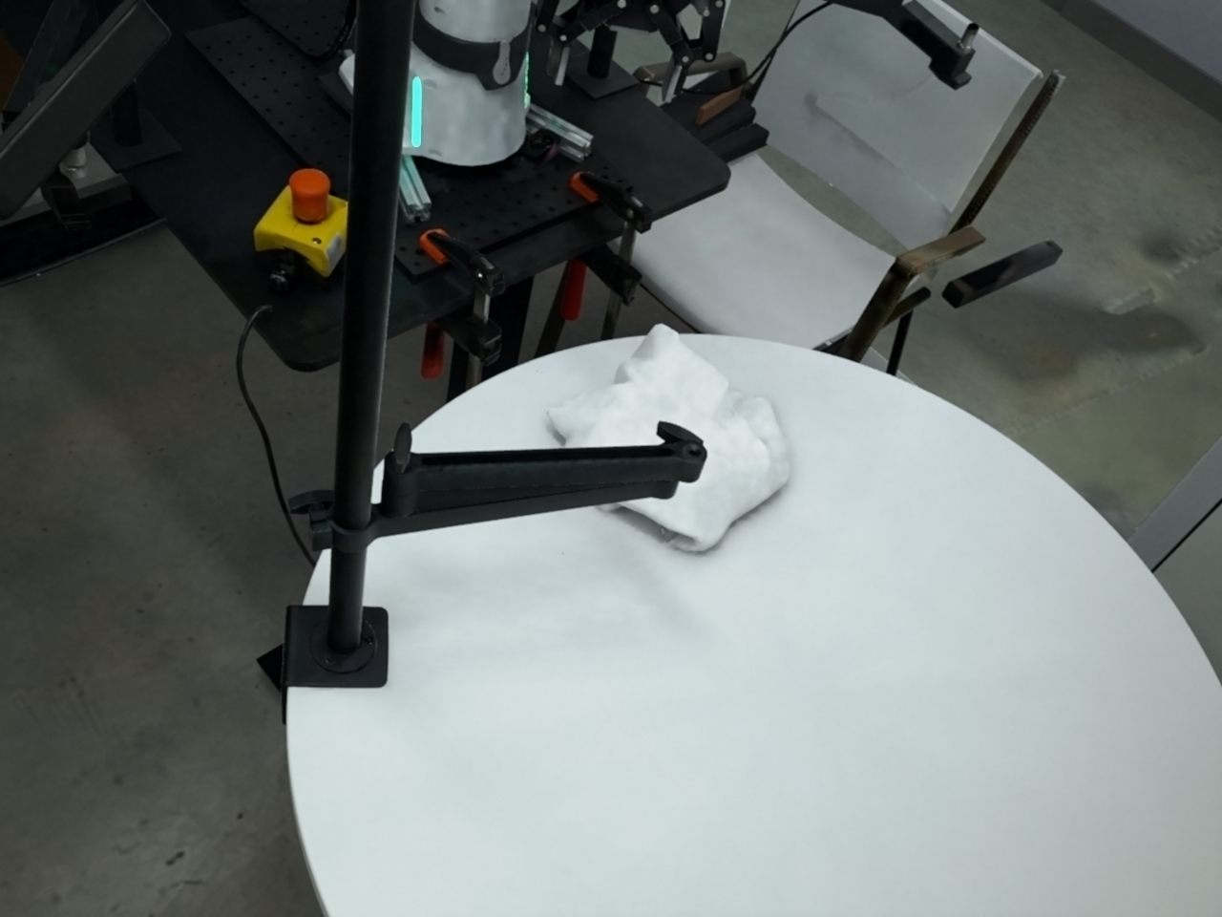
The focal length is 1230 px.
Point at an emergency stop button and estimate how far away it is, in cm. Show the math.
Location: (308, 225)
Edge pixels: (299, 282), (301, 170)
Size in pixels = √((301 - 299)² + (282 - 170)²) = 112 px
True size ≈ 11.1 cm
Depth = focal length · true size / size in pixels = 1230 · 11.1 / 112 = 121.9 cm
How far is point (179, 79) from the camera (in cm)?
137.1
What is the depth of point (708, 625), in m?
1.146
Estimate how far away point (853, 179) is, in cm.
205.0
